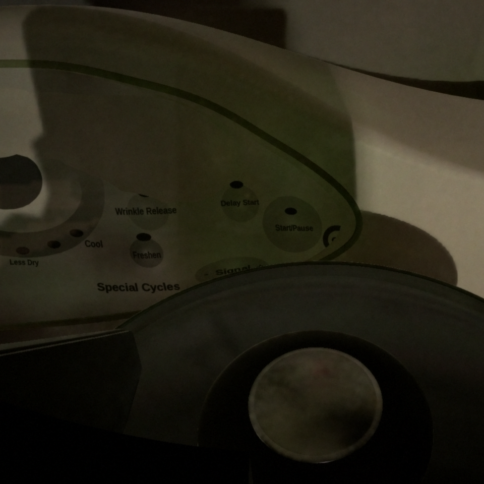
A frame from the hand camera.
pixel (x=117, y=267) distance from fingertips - 0.233 meters.
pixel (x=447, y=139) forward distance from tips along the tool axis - 0.231 meters.
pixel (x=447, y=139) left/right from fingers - Right: 0.071 meters.
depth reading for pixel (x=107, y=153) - 0.322 meters.
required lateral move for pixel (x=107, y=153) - Left.
